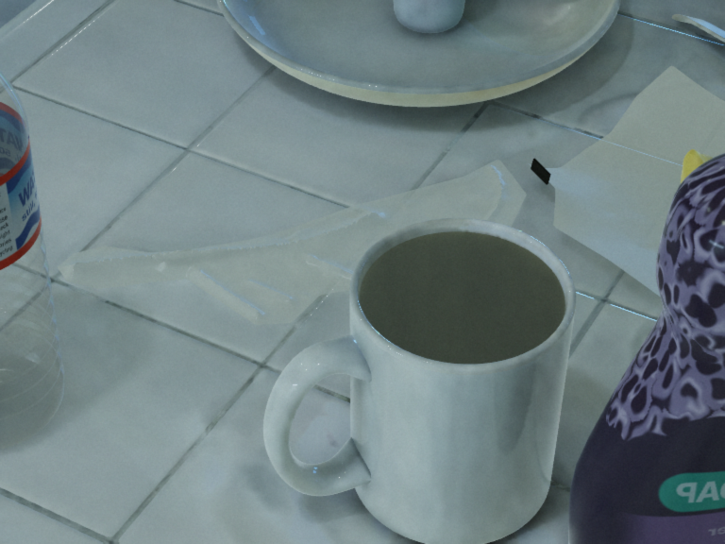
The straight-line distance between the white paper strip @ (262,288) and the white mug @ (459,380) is 0.189 metres.
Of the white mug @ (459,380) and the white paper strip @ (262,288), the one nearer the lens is the white mug.
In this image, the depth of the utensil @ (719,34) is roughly 0.888 metres.
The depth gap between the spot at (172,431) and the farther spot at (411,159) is 0.139 metres.
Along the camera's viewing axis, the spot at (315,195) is 0.812 metres out.
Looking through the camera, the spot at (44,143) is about 0.840 metres away.
